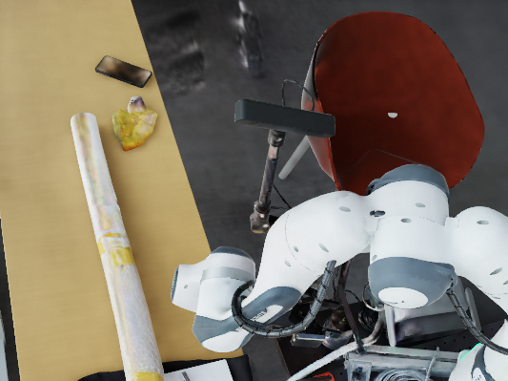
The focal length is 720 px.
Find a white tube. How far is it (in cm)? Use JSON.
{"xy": [147, 370], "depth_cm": 143.0}
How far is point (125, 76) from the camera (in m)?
2.04
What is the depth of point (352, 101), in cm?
267.6
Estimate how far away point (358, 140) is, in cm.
261.0
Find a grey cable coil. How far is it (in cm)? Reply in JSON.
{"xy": [393, 370], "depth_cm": 145.5}
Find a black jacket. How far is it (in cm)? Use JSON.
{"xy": [238, 366], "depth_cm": 153.8}
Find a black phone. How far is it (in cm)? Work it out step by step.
Location: (137, 77)
Endpoints: (99, 62), (148, 80)
Span in pixels = sqrt((148 - 99)**2 + (80 - 62)**2) = 52 px
Physical span ~ 15.1 cm
Depth = focal length * physical span / span in pixels = 720 * 15.1 / 52 = 209.1 cm
